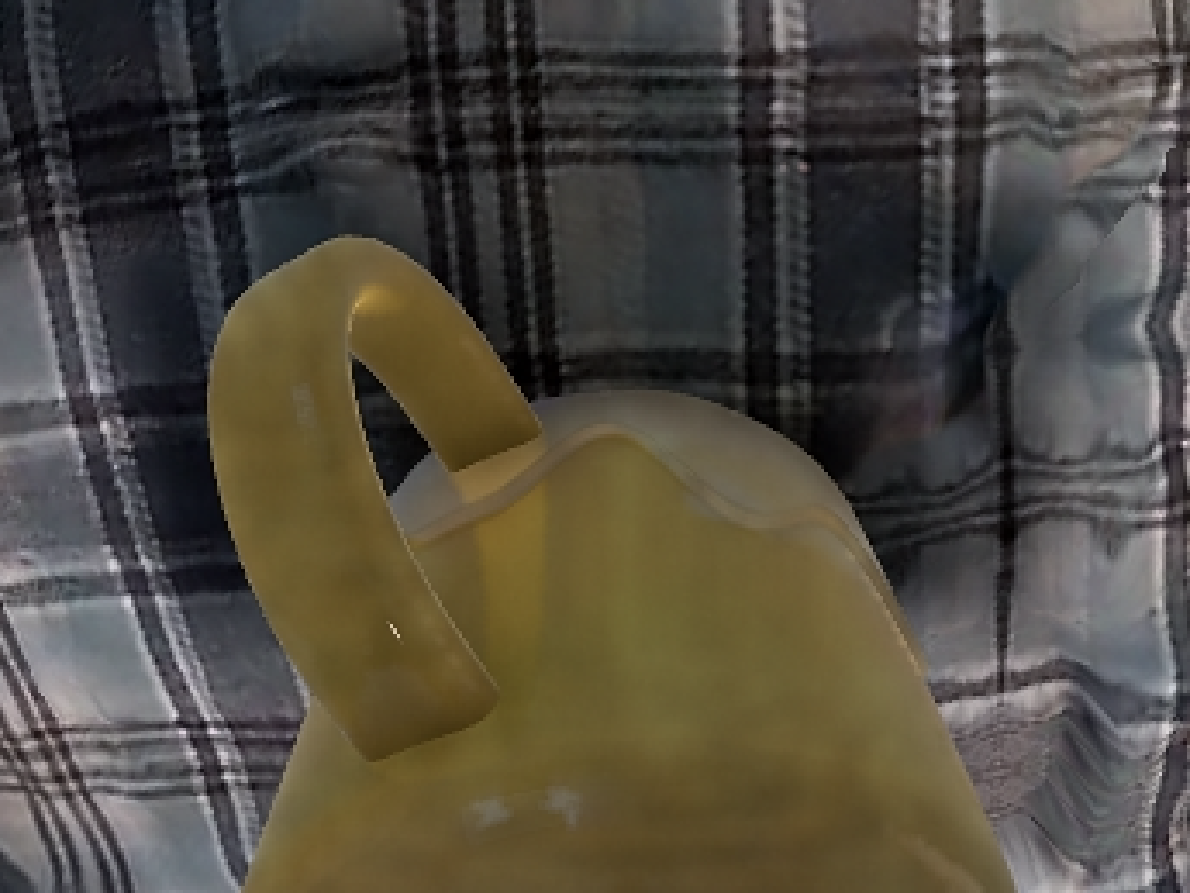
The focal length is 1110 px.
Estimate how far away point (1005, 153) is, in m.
0.141
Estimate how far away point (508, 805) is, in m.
0.085
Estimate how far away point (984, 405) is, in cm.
16.1
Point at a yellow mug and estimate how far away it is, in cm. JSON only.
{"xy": [643, 863], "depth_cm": 8.2}
